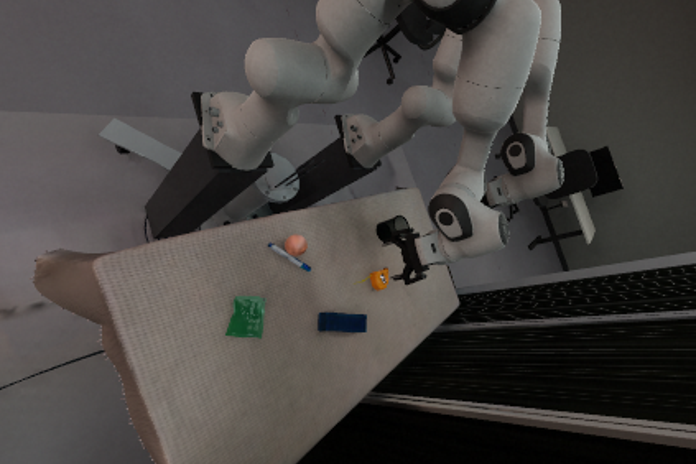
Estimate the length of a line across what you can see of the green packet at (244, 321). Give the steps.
Actual size ≈ 9.5 cm
Opposite edges: (243, 337), (248, 296)
Size in the image = √((248 − 243)² + (337 − 296)²) = 41 px
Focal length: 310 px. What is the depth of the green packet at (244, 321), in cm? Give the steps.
Depth = focal length × actual size ÷ size in the image = 310 × 9.5 ÷ 41 = 71.8 cm
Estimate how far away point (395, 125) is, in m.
1.049
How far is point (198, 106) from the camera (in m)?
0.802
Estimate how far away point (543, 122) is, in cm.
88.5
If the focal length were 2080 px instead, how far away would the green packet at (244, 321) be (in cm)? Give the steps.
Depth = focal length × actual size ÷ size in the image = 2080 × 9.5 ÷ 41 = 482.0 cm
